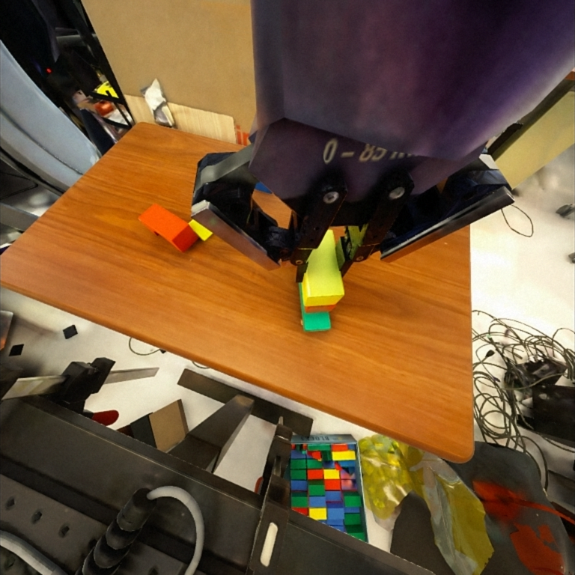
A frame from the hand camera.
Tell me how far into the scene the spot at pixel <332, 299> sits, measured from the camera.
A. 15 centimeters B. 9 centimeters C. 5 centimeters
A.

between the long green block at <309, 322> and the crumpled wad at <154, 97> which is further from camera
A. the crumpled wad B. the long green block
A.

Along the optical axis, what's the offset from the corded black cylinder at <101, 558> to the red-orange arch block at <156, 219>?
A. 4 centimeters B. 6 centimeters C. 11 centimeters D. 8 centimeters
C.

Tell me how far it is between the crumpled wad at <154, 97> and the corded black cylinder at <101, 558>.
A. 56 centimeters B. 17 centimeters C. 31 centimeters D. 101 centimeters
A.

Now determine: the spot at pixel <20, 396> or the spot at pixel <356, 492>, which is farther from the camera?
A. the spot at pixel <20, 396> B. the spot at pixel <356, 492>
B.

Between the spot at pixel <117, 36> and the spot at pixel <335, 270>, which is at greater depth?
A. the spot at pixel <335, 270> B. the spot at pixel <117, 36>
B.

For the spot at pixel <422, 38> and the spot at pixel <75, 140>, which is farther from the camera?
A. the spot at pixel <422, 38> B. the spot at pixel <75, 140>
B.

